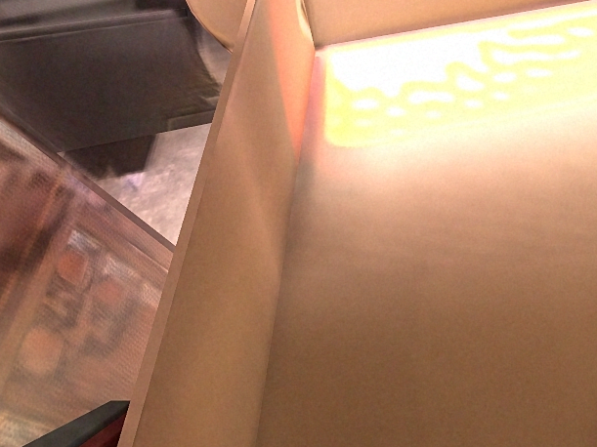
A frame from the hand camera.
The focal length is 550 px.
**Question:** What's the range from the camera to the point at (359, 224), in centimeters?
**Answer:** 18.7 cm, roughly.

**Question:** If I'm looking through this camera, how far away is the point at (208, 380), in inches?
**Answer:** The depth is 4.5 in.

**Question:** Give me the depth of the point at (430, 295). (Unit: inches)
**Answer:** About 6.5 in from the camera.

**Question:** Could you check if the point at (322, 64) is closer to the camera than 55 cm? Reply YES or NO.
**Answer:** YES

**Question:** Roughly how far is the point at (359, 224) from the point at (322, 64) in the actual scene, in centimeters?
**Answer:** It's about 9.6 cm.

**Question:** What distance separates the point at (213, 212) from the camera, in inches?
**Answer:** 4.5 in or so.

